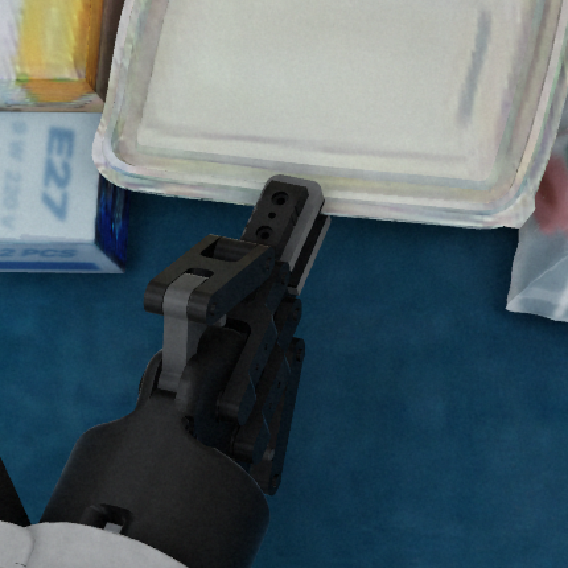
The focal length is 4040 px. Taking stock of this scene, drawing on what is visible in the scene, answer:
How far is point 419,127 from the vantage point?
4.899 ft

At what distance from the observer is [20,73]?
154.8 cm

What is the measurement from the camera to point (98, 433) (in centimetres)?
141.4

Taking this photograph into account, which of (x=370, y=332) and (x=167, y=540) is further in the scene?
(x=370, y=332)

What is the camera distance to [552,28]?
1.503 m

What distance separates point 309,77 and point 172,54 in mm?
56

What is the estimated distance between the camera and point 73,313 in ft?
5.198

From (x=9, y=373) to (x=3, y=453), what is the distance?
1.30 inches

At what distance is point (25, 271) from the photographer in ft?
5.228

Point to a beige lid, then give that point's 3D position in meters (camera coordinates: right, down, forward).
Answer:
(270, 0), at (-0.005, -0.108, 1.534)

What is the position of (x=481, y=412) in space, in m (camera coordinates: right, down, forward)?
(0.074, 0.049, 1.524)

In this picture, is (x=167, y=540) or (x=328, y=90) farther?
(x=328, y=90)

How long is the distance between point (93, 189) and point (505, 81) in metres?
0.171

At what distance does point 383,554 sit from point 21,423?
159 mm

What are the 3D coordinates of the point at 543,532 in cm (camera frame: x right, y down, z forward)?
(9.6, 9.2, 150.1)

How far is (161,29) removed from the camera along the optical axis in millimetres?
1539

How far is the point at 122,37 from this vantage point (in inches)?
60.81
